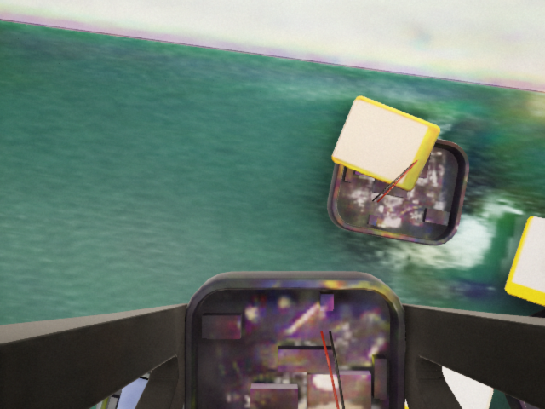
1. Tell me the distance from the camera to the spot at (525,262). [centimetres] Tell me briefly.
That's 15.4 cm.
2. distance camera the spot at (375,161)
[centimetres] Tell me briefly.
Maybe 14.6 cm.
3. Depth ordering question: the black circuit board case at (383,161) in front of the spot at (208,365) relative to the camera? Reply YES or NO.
NO
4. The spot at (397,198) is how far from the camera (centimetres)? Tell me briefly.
Approximately 15.2 cm.
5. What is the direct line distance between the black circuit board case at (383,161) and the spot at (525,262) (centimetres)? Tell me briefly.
The distance is about 7.2 cm.
